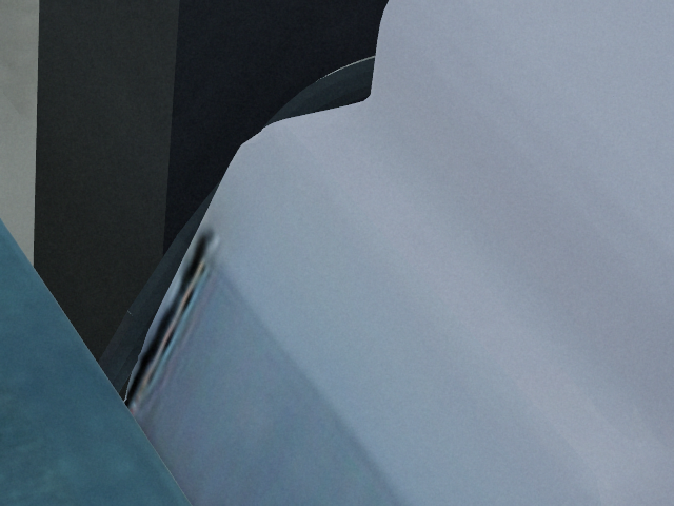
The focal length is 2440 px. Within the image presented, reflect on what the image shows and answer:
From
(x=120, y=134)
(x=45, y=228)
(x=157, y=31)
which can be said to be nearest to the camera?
(x=157, y=31)

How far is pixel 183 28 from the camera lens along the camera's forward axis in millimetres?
970

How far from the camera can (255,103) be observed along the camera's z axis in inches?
39.90

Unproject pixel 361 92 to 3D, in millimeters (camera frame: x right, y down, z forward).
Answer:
(10, -64, 969)

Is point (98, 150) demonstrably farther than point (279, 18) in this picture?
Yes

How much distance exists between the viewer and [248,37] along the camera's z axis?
989mm

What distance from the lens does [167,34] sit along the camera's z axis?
0.979 meters

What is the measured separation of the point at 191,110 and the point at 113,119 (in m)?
0.070

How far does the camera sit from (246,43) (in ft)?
3.251

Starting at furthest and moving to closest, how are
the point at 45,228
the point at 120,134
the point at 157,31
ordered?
the point at 45,228
the point at 120,134
the point at 157,31

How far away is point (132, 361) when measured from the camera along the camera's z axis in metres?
1.006

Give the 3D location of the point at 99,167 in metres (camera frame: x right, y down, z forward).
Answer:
(-0.106, -0.038, 1.087)

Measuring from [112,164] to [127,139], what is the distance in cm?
2.8

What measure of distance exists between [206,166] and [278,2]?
0.080m

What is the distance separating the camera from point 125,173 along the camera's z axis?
105.9 cm

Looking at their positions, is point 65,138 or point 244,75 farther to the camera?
point 65,138

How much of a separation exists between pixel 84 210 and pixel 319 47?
16.5 cm

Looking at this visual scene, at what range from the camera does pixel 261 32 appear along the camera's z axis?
3.251ft

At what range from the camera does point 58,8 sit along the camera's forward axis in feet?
3.568

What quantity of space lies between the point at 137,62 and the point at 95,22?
44mm

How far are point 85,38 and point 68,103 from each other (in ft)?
0.158

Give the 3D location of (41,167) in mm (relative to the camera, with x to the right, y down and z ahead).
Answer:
(-140, -41, 1159)

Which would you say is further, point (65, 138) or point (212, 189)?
point (65, 138)
